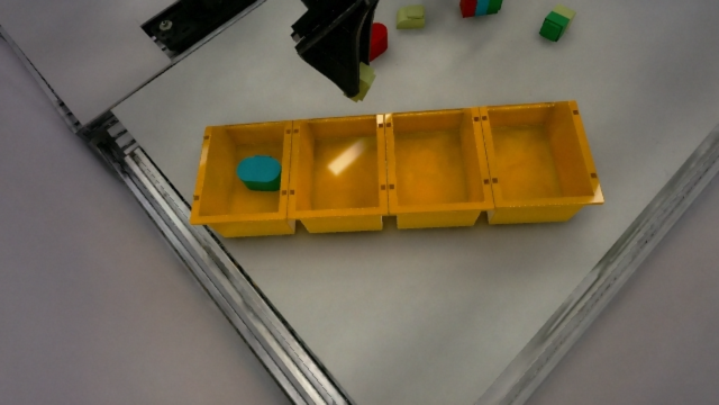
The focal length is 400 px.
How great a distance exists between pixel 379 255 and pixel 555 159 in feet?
0.90

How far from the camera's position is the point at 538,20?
0.66 meters

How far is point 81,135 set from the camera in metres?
0.67

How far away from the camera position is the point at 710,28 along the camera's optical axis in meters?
0.62

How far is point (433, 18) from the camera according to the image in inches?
26.98

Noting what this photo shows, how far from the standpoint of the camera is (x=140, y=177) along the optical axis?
628 millimetres

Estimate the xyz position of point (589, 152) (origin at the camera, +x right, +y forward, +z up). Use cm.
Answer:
(27.2, 46.8, 5.9)

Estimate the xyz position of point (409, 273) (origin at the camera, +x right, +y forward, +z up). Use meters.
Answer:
(0.064, 0.509, -0.092)

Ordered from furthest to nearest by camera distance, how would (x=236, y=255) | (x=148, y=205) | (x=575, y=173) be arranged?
(x=148, y=205), (x=236, y=255), (x=575, y=173)

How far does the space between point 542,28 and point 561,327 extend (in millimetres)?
458

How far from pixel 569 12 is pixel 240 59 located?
0.54 m

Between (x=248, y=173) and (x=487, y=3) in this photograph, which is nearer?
(x=248, y=173)

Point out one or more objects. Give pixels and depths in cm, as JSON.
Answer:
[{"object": "blue oval toy brick", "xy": [261, 179], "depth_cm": 54.7}, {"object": "yellow container", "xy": [448, 183], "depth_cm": 55.2}, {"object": "yellow bin", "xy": [214, 201], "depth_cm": 52.6}]

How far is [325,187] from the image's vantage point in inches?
22.39

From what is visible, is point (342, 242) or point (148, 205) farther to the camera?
point (148, 205)

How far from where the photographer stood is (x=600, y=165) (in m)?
0.55

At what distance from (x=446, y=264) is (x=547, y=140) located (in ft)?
0.78

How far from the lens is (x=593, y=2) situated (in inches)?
26.21
